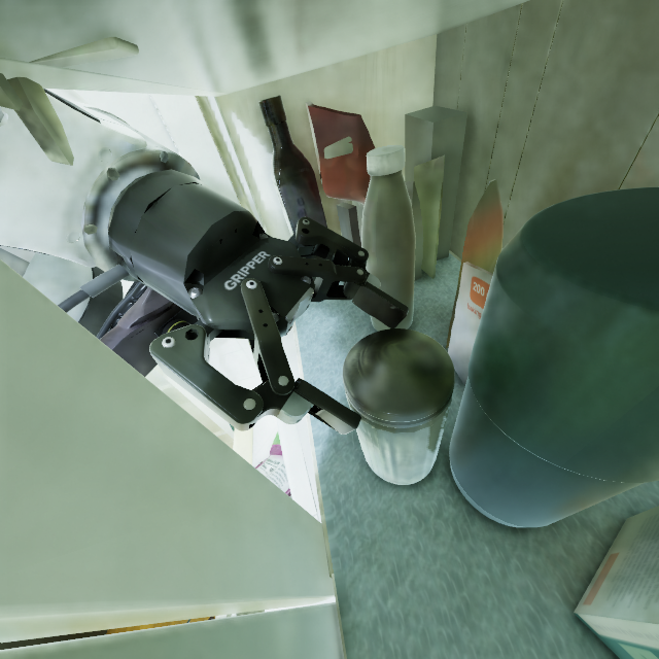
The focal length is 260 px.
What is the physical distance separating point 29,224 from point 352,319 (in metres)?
0.33

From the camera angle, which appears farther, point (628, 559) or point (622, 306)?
point (628, 559)

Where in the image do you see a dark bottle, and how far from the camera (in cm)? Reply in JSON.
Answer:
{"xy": [290, 166], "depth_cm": 36.1}

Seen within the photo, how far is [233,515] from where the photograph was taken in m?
0.09

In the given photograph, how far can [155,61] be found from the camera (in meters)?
0.07

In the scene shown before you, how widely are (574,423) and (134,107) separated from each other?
46.1 centimetres

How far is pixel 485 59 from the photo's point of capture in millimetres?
291

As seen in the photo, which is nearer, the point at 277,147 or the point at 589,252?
the point at 589,252

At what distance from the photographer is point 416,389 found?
0.14m

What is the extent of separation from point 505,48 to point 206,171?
36.4 cm

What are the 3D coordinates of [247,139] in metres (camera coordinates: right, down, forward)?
(-0.120, -0.278, 0.375)

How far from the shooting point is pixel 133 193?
0.13 meters

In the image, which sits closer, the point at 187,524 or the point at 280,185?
the point at 187,524

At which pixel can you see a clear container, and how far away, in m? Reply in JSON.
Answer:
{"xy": [421, 445], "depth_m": 0.165}

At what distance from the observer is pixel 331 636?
0.527 ft

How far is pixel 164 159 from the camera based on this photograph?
5.87 inches

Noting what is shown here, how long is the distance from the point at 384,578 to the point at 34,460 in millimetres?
237

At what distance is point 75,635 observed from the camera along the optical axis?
1.03 metres

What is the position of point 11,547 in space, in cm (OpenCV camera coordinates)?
(-4.5, 3.1, 3.7)
